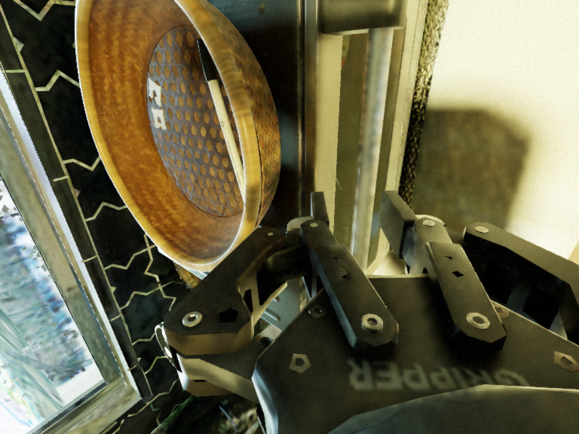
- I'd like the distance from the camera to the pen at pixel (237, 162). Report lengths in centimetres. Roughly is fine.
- Approximately 25 cm.
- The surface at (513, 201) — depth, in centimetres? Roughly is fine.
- Approximately 36 cm.
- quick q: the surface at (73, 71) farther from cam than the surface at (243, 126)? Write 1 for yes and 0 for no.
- 1
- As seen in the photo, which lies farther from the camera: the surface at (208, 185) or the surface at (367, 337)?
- The surface at (208, 185).
